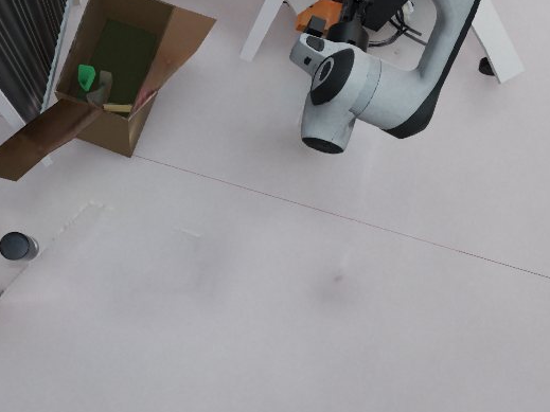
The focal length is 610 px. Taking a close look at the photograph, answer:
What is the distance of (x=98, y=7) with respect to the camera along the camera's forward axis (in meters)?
1.375

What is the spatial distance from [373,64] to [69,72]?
2.393ft

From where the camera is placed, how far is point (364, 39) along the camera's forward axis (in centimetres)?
101.6

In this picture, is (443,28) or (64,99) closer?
(443,28)

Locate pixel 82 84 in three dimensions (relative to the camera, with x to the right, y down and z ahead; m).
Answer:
(-0.437, -0.276, 1.358)

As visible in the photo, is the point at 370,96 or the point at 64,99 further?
the point at 64,99

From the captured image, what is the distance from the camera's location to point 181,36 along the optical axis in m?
1.308

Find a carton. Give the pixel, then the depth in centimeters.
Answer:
(136, 6), 136.2 centimeters

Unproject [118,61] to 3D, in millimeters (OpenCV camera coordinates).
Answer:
(-372, -342, 1422)

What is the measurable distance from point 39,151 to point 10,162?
60mm

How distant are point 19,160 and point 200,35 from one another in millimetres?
464

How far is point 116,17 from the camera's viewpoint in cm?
145.0

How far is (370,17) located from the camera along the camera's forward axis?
71.39 inches

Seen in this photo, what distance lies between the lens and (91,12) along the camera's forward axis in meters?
1.324

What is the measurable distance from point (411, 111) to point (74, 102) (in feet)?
2.332

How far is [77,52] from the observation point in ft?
4.331

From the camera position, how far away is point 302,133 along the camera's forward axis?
3.173 ft

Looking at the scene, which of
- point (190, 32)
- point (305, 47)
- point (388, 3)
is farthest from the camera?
point (388, 3)
